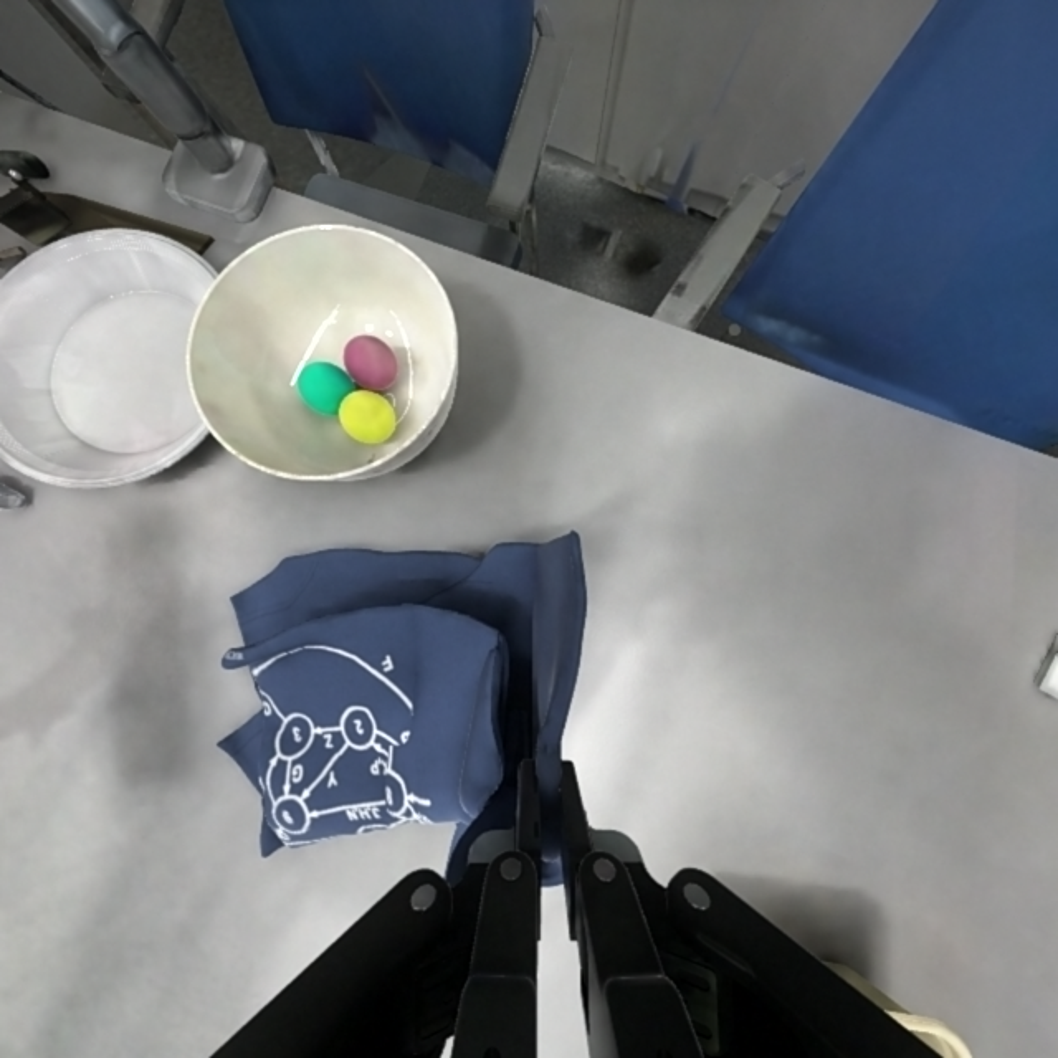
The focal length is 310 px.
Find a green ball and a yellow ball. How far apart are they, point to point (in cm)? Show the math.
Green ball: pixel (319, 395), depth ≈ 23.0 cm
Yellow ball: pixel (356, 410), depth ≈ 22.5 cm
Offset in the image plane ≈ 3.3 cm
Depth offset = 23.0 − 22.5 = 0.5 cm
Total distance = √(offset in the image plane² + depth offset²) = √(3.3² + 0.5²) = 3.3 cm
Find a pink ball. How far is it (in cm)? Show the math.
Pixel: (372, 372)
Edge pixels: (353, 380), (387, 345)
Apparent size = √((387 − 353)² + (380 − 345)²) = 49 px
Actual size ≈ 3.8 cm
Depth = focal length × actual size ÷ apparent size = 310 × 3.8 ÷ 49 = 24.0 cm
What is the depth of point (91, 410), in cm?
27.5
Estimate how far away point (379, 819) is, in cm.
20.1
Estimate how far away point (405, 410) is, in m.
0.267
